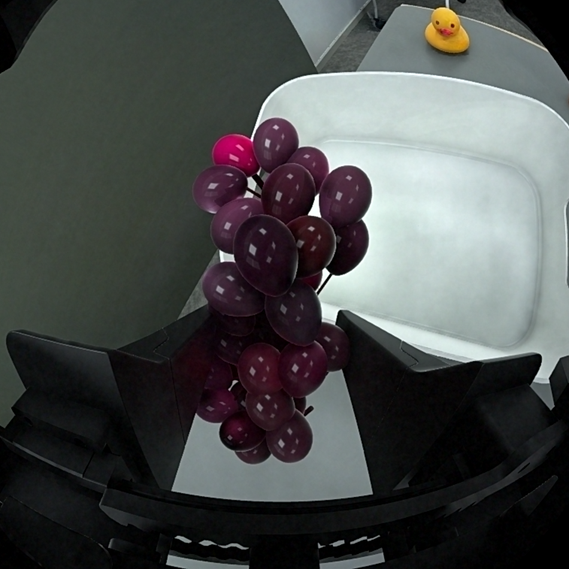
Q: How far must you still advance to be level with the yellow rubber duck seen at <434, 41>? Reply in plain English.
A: The fingertips would come level with the yellow rubber duck seen at <434, 41> after a forward move of 0.205 m.
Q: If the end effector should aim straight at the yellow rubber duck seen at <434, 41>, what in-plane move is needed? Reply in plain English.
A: Relative to where the gripper currently aims, the yellow rubber duck seen at <434, 41> lies 0.221 m right and 0.274 m up.
